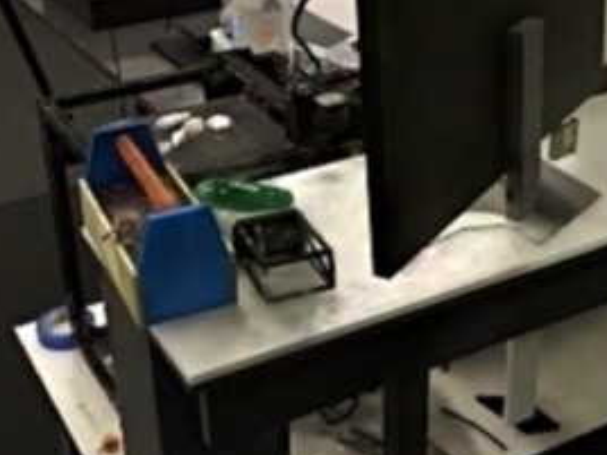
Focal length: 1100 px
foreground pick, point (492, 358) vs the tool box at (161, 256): the tool box at (161, 256)
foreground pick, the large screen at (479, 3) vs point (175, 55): the large screen at (479, 3)
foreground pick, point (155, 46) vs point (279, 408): point (279, 408)
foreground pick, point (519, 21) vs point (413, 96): point (413, 96)
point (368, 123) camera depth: 1.05 m
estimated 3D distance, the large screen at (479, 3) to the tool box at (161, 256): 0.43 m
